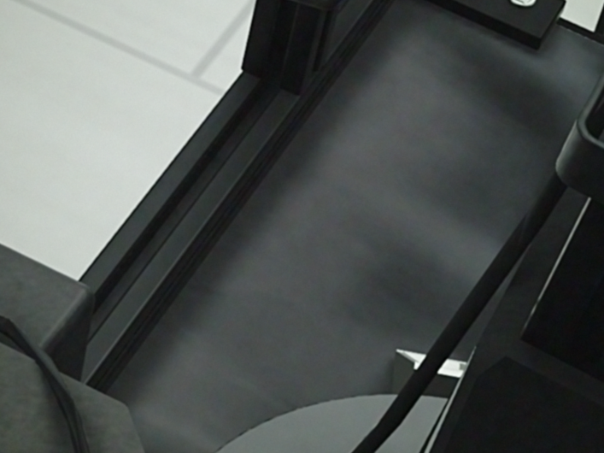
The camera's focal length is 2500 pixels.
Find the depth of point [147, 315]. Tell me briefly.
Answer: Point [147, 315] appears at a camera distance of 0.687 metres.
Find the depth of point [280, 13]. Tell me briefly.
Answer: Point [280, 13] appears at a camera distance of 0.726 metres.
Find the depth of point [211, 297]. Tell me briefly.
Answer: Point [211, 297] appears at a camera distance of 0.703 metres.
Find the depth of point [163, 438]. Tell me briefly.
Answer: Point [163, 438] appears at a camera distance of 0.665 metres.
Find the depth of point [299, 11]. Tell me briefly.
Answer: Point [299, 11] appears at a camera distance of 0.715 metres.
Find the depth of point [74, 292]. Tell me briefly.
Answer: Point [74, 292] appears at a camera distance of 0.580 metres.
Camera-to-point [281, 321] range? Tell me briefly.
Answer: By my estimate, point [281, 321] is 0.701 metres from the camera.
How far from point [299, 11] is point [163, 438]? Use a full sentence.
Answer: The real-world distance between point [163, 438] and point [299, 11] is approximately 0.133 metres.
